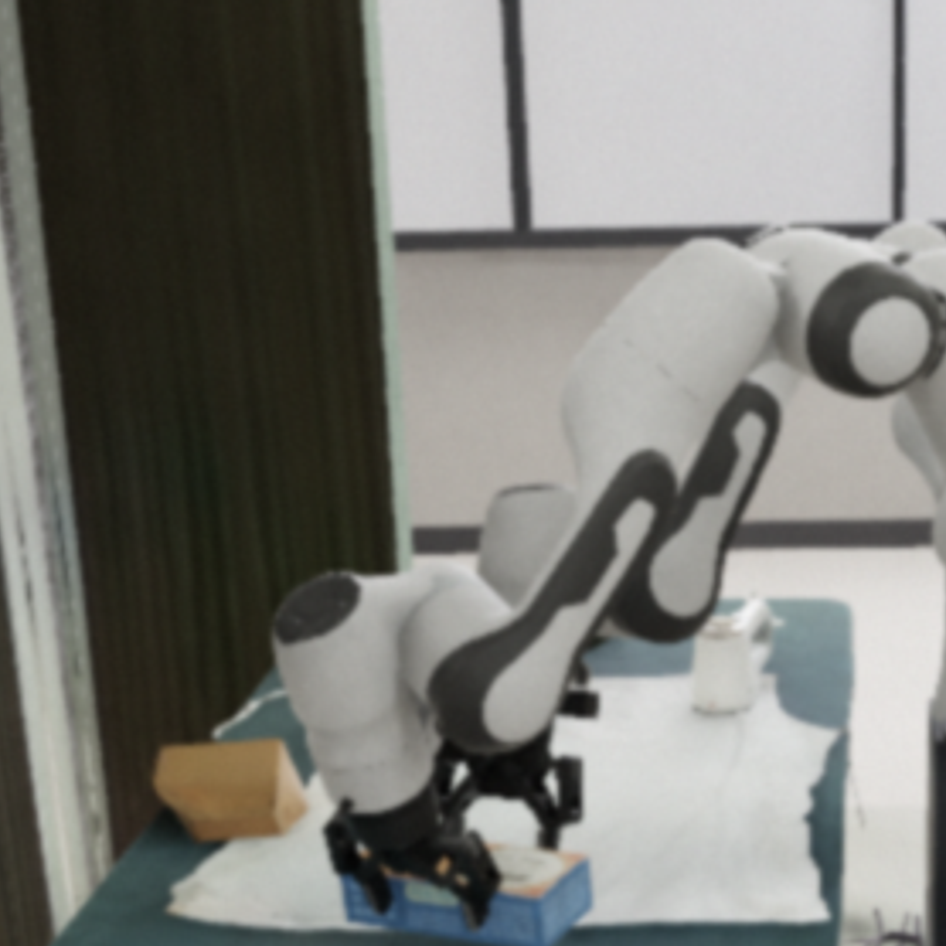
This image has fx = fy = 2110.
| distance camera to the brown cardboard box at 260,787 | 2.1 m |
